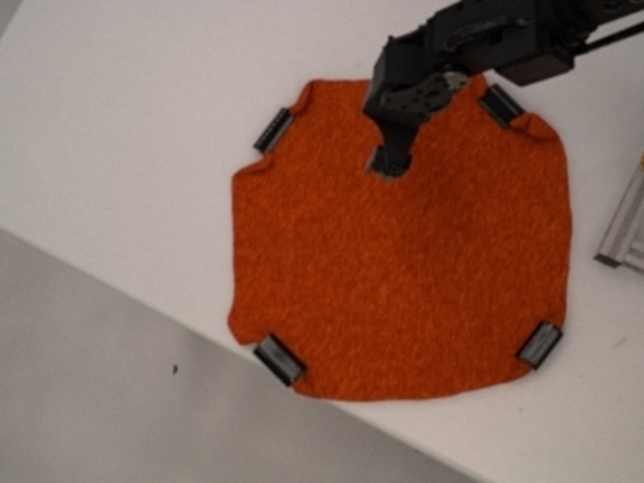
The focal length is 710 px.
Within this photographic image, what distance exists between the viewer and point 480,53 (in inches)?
15.97

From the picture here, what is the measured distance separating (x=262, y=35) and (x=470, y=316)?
0.34 meters

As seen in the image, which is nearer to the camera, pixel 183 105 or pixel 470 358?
pixel 470 358

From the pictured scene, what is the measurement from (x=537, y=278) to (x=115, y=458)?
1027mm

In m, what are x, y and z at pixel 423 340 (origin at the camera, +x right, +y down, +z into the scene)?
(0.088, 0.087, 0.625)

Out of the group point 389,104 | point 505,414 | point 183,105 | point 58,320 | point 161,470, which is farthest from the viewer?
point 58,320

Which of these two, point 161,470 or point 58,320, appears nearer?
point 161,470

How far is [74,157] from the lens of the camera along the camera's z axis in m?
0.71

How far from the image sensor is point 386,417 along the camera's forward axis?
2.025 feet

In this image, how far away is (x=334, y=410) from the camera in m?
1.34

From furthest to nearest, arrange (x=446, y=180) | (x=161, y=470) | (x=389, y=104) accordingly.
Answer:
(x=161, y=470), (x=446, y=180), (x=389, y=104)

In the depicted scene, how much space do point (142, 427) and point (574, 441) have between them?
982 millimetres

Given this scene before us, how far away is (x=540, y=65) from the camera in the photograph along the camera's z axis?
39.1cm

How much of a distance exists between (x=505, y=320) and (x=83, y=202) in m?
0.42

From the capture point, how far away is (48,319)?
1.45 metres

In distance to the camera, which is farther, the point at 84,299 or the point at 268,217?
the point at 84,299

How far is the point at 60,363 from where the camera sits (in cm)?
142.5

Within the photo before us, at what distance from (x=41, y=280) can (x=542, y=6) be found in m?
1.32

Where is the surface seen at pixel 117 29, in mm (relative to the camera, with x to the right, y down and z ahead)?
(-213, -222, 734)

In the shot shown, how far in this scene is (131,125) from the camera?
0.71 meters

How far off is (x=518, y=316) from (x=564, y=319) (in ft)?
0.12

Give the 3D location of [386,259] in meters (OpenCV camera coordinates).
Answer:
(0.058, 0.017, 0.645)

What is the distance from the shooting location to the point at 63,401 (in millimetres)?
1407
